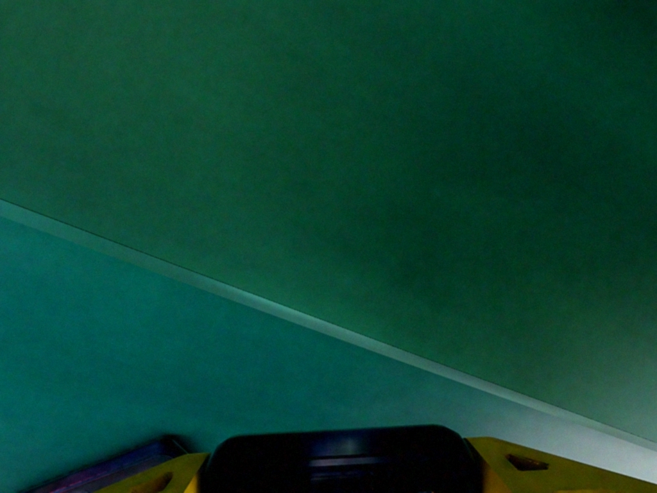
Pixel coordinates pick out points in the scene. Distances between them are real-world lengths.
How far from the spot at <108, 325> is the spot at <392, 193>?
About 12 cm

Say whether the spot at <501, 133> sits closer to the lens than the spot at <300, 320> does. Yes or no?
Yes

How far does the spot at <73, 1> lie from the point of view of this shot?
About 12 cm

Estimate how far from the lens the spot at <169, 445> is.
About 21 cm

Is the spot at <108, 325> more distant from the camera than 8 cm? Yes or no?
Yes

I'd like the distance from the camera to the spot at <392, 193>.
About 16 cm

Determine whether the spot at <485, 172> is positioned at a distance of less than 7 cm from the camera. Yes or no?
No

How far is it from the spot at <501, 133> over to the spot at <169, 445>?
About 19 cm

